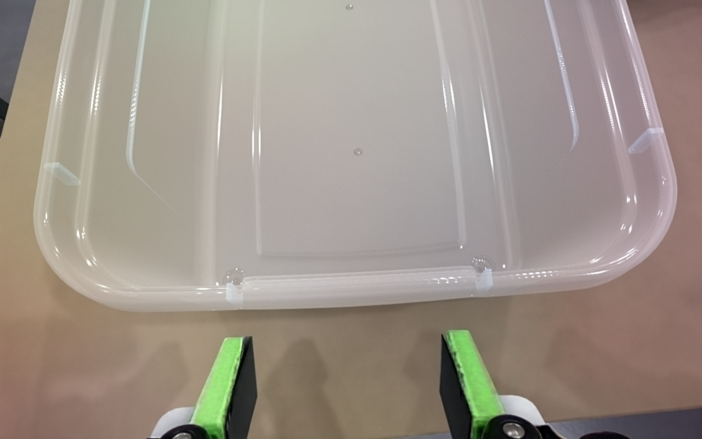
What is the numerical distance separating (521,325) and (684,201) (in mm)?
120

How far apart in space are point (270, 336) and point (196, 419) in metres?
0.13

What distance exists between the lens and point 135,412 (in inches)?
9.21

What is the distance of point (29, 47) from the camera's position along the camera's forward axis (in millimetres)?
324

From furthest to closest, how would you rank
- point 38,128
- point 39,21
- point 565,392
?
point 39,21 → point 38,128 → point 565,392

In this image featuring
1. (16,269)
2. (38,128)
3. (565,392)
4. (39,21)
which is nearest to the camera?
(565,392)

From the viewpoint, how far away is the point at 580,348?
0.782 feet

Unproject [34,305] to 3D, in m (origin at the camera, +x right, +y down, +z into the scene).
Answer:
(-0.170, 0.046, 0.256)

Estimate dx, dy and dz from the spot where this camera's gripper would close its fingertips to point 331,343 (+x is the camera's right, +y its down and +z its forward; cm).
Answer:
(-0.9, 2.0, 8.8)

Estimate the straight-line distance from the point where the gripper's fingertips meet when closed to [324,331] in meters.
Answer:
0.09

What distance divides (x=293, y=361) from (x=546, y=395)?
0.12m

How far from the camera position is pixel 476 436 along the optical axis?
11.3 cm

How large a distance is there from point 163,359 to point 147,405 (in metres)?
0.02

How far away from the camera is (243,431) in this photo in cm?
13.2

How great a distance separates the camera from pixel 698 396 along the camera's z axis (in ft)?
0.75

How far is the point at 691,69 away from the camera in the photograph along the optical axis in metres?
0.30

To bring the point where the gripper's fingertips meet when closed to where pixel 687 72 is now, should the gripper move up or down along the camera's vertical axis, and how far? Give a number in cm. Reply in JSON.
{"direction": "up", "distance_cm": 13.6}

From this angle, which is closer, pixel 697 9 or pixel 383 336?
pixel 383 336

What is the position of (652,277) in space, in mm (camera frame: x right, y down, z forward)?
(159, 31, 251)

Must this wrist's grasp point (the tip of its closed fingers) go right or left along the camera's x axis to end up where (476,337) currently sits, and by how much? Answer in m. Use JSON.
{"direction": "right", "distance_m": 0.065}

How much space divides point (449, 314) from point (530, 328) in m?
0.04

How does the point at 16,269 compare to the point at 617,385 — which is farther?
the point at 16,269

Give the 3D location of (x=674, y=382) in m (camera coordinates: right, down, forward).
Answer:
(0.157, 0.079, 0.231)

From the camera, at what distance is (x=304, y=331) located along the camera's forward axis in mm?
246

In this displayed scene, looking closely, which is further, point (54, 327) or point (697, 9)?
point (697, 9)

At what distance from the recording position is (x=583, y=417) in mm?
227

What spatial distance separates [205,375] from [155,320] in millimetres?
41
